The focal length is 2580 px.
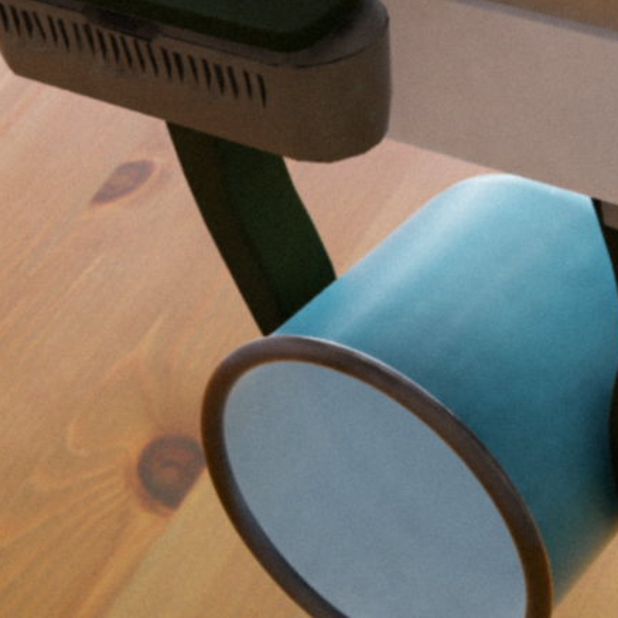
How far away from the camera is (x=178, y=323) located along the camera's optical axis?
743mm

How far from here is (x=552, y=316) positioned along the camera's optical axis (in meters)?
0.532

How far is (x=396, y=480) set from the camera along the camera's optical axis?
0.596 m

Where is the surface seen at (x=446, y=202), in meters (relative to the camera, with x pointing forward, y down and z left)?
(0.564, -0.023, -0.030)

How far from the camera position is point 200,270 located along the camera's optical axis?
761 millimetres

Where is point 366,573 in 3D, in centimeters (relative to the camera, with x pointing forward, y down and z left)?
(58.1, 6.0, -1.3)

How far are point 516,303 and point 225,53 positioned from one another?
0.419 ft

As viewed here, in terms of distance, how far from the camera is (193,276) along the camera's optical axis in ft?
2.490

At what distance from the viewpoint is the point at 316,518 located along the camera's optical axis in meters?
0.583

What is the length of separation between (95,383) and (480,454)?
24.1 centimetres

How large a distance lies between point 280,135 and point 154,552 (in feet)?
0.846

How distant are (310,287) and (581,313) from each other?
0.070 meters

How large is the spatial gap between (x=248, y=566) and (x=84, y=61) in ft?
0.769

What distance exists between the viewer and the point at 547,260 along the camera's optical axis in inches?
21.29

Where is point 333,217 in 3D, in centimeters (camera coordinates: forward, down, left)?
(77.1, -2.7, -0.7)

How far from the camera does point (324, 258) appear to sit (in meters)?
0.580

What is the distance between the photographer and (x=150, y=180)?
2.631 ft

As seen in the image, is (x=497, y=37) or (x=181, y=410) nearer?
(x=497, y=37)

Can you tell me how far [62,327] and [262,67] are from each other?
339mm
